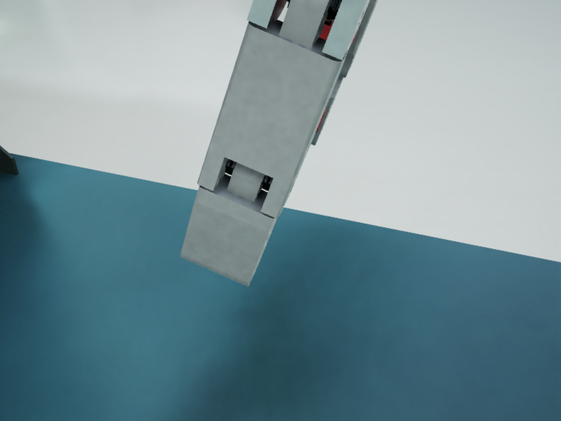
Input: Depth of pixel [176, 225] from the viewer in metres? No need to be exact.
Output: 0.56 metres.
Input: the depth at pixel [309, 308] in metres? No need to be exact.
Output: 0.49 metres.
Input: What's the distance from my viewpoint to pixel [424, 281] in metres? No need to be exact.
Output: 0.51 metres.
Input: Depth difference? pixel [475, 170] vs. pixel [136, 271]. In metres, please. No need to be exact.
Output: 1.53 metres.
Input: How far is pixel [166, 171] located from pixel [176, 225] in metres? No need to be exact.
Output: 1.51 metres.
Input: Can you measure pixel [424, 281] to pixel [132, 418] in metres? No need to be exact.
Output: 0.22 metres.
